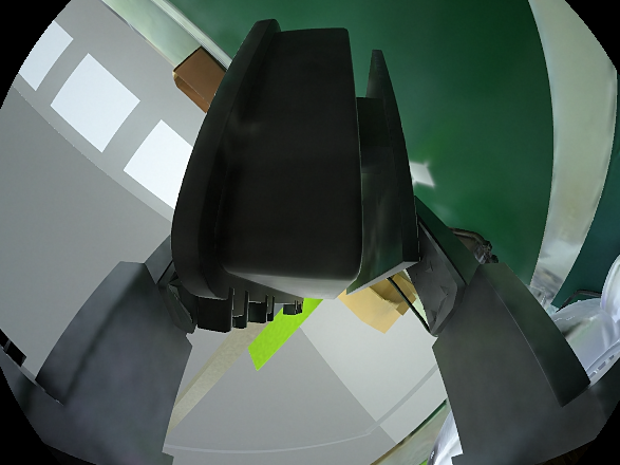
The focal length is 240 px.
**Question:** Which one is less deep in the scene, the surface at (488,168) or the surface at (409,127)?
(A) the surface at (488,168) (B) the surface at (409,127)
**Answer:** A

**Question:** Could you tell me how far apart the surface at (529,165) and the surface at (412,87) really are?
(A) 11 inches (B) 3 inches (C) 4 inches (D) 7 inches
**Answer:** C

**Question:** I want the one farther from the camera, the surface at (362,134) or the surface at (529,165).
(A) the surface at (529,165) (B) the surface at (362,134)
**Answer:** A

